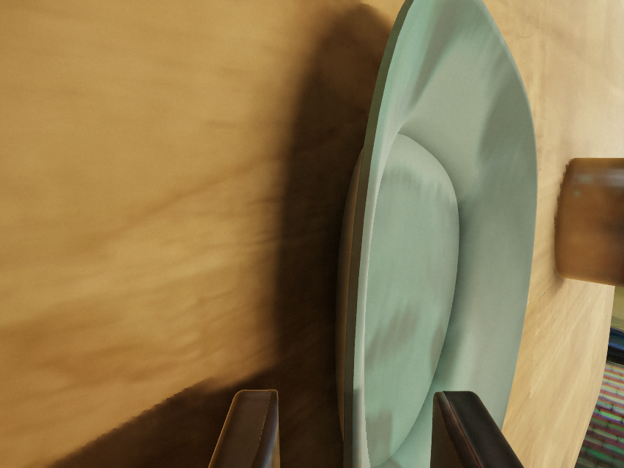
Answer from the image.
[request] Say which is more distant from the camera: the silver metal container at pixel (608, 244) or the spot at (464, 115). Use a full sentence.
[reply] When the silver metal container at pixel (608, 244) and the spot at (464, 115) are compared by camera distance, the farther is the silver metal container at pixel (608, 244).
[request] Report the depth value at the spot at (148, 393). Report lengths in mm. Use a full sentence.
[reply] The depth of the spot at (148, 393) is 76 millimetres.
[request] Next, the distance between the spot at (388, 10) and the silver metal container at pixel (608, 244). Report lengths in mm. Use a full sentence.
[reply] The spot at (388, 10) and the silver metal container at pixel (608, 244) are 251 millimetres apart.
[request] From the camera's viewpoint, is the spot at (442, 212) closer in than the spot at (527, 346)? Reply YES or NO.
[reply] YES
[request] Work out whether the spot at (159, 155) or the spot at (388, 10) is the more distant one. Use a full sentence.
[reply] Between the spot at (159, 155) and the spot at (388, 10), the object deeper in the scene is the spot at (388, 10).
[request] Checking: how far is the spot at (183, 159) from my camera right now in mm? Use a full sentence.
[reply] From the lens, the spot at (183, 159) is about 77 millimetres away.
